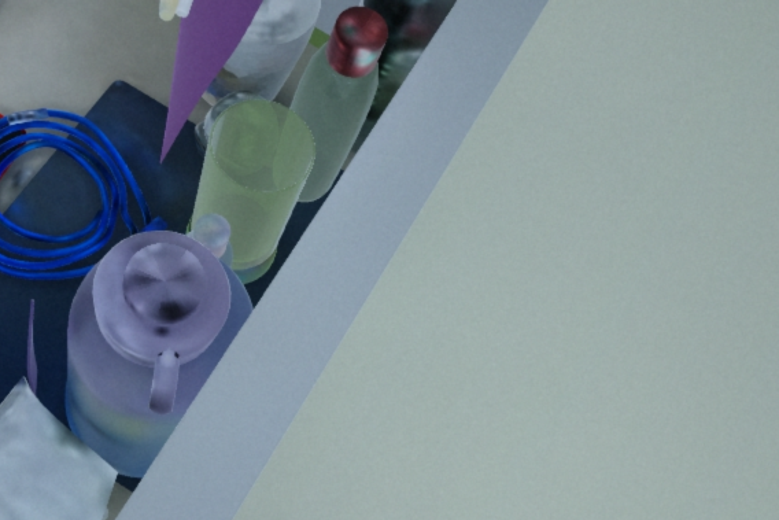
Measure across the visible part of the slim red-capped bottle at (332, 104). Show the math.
Physical span ≈ 5.5 cm
Opposite edges: (297, 89), (365, 118)
Apparent span = √((365 − 297)² + (118 − 89)²) = 74 px
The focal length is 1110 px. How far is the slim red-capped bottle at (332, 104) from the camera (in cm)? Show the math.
Distance = focal length × physical span / apparent span = 1110 × 5.5 / 74 = 82.5 cm
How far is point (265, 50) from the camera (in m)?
0.855
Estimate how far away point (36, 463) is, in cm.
71.7
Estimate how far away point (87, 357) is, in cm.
67.2
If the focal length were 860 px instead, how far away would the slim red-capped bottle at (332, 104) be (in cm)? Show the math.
Distance = focal length × physical span / apparent span = 860 × 5.5 / 74 = 63.9 cm
